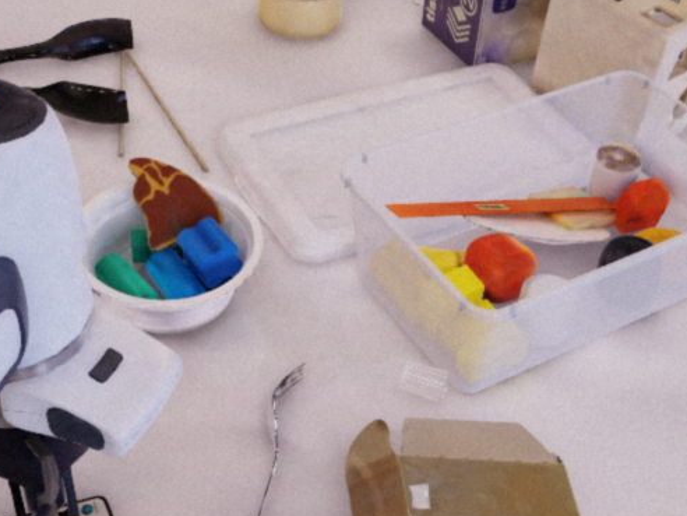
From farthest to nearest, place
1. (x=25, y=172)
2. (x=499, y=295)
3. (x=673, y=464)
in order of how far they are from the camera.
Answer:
(x=499, y=295), (x=673, y=464), (x=25, y=172)

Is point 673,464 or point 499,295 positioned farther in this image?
point 499,295

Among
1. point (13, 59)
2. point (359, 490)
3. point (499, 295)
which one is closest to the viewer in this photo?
point (359, 490)

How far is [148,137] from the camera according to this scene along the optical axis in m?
1.079

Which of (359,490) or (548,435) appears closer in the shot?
(359,490)

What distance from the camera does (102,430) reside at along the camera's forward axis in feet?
1.795

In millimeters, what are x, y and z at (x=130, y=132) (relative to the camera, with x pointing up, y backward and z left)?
(123, -1084, 209)

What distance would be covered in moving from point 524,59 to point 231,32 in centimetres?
32.7

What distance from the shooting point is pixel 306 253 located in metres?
0.959

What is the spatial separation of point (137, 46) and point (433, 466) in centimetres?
64.9

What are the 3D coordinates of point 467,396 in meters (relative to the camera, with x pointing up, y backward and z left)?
(-0.108, -0.870, -0.096)

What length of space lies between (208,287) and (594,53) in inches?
18.37

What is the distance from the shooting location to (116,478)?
78.5 cm

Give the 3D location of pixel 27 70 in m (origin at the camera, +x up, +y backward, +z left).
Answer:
(0.195, -1.147, 0.329)

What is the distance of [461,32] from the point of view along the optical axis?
120.6 cm

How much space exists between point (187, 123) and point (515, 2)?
14.53 inches

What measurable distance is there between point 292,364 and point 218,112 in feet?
1.130

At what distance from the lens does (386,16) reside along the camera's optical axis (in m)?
1.286

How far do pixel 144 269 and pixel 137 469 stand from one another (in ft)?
0.651

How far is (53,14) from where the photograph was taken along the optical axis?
1231 millimetres

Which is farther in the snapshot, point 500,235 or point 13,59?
point 13,59

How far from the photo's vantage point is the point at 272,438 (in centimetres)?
81.2

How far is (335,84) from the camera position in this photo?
1173 mm
